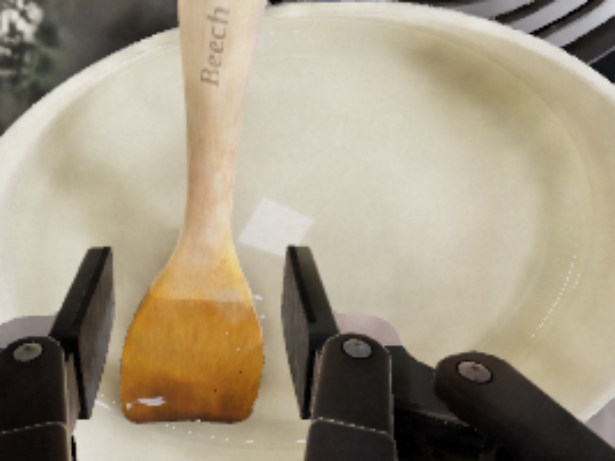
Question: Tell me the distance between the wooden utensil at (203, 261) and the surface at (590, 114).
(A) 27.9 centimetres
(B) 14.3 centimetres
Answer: B

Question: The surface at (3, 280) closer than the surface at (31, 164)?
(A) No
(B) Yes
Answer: A

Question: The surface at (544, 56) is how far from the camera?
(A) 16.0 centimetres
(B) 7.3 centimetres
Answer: A

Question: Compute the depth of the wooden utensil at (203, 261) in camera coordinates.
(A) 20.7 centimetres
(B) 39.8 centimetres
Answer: A

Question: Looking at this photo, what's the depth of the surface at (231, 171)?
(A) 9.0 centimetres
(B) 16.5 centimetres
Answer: B

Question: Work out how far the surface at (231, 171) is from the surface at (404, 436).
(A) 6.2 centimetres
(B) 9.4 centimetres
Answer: B

